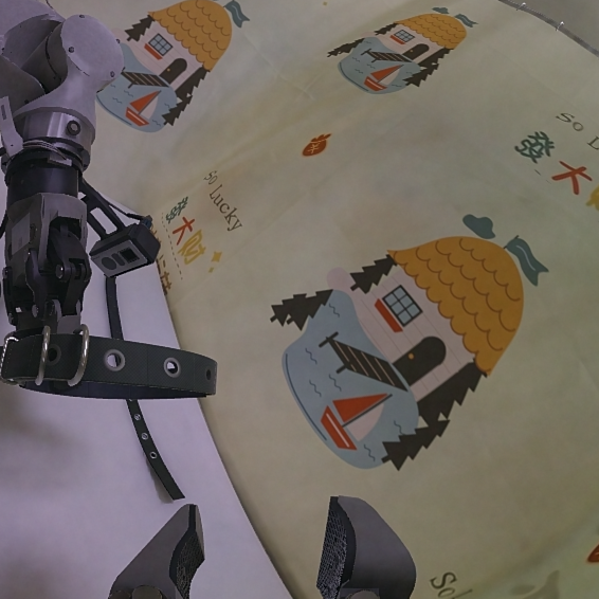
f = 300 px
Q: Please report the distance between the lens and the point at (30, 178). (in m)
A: 0.126 m.
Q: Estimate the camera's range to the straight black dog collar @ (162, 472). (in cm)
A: 28.6 cm.
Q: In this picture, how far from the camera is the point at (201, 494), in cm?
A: 32.1 cm.
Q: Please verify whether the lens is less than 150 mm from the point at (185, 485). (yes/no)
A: No.
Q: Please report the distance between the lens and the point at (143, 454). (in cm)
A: 29.6 cm.
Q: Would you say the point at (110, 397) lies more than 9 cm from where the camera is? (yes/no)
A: Yes.
